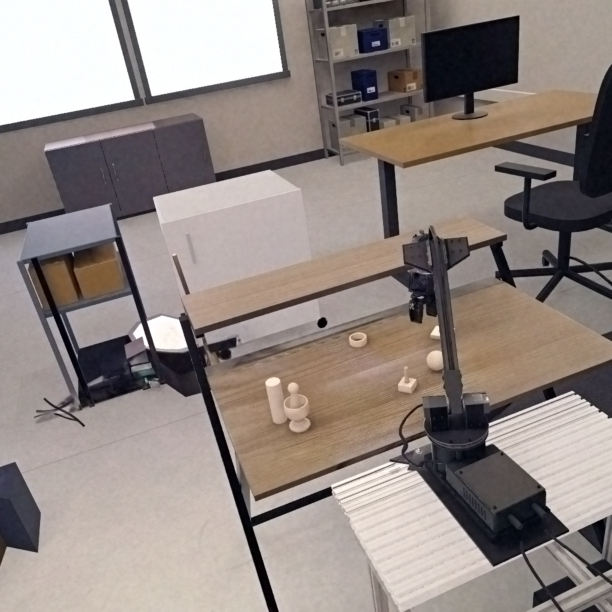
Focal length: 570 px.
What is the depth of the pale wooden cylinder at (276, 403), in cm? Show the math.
True span ≈ 9.5 cm
Edge pixels: (271, 377), (281, 423)
Span in the image = sqrt((281 - 271)^2 + (423 - 377)^2) = 47 px
Distance = focal length * true span / span in the image = 570 * 9.5 / 47 = 115.2 cm
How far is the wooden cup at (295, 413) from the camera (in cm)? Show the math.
True span ≈ 4.3 cm
Edge pixels: (286, 416), (308, 411)
Span in the image = sqrt((308 - 286)^2 + (416 - 411)^2) = 23 px
Distance = focal length * true span / span in the image = 570 * 4.3 / 23 = 106.6 cm
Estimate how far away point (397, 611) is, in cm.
78.9
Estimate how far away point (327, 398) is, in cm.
116.5
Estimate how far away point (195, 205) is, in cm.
252.2
